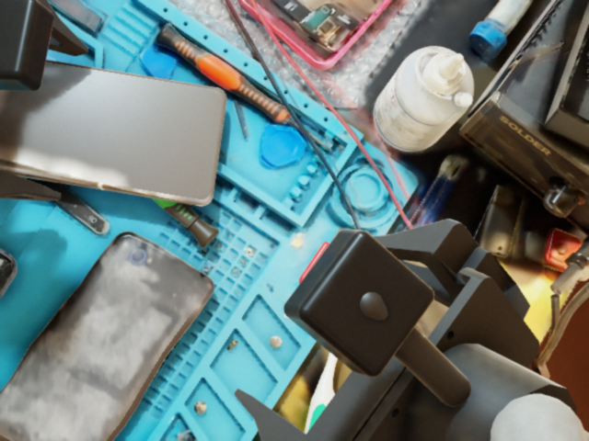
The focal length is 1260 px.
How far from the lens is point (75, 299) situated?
2.448 feet

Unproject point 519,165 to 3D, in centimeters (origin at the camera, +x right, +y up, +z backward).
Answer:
(13.8, 3.4, -77.6)

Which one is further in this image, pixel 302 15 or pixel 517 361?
pixel 302 15

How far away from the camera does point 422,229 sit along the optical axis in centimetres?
57.0

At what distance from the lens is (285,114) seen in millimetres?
780

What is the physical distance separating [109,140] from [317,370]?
0.187 m

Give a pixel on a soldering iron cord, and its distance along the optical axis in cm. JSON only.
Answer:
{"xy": [566, 315], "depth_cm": 69.8}

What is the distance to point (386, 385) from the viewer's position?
52.5cm

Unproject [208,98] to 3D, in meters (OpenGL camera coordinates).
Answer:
(-0.052, 0.074, -0.767)

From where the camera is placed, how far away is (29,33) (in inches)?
23.70

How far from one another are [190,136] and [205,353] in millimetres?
131

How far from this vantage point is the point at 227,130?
78.5cm

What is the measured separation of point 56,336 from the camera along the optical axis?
2.432ft

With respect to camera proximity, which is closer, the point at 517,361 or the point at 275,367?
the point at 517,361

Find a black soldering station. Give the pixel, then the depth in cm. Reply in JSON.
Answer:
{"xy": [534, 149], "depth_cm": 74.1}

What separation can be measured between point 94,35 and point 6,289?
16.7 cm

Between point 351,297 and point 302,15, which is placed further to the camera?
point 302,15

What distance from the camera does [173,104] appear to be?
2.507 ft

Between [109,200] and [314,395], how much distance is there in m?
0.172
